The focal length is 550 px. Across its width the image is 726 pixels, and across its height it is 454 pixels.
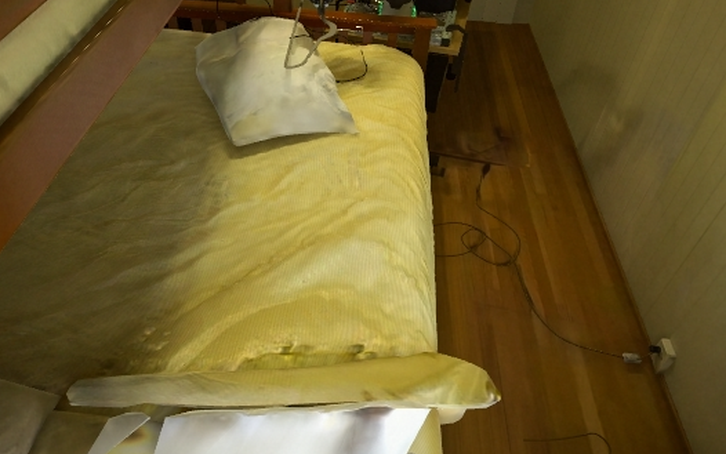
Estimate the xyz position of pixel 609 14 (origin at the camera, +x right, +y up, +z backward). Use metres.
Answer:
(1.266, 1.093, -2.839)

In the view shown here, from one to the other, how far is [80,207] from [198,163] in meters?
0.348

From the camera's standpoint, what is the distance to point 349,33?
8.073 feet

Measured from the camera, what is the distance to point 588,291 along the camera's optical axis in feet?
7.857

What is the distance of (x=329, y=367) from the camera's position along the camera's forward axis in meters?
1.145

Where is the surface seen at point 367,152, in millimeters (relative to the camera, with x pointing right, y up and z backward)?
(14, 230, -1692)

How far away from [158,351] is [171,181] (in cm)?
59.7

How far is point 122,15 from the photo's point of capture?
80.9cm

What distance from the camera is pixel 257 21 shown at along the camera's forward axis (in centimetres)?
196.6

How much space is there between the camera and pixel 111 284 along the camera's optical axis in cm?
133.0

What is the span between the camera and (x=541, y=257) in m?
2.527

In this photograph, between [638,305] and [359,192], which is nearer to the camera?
[359,192]

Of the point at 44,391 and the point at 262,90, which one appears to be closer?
the point at 44,391

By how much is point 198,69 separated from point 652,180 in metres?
1.852

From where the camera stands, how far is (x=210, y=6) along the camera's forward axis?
2162 mm

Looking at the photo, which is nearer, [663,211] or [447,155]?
[663,211]

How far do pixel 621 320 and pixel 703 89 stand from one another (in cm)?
95.0

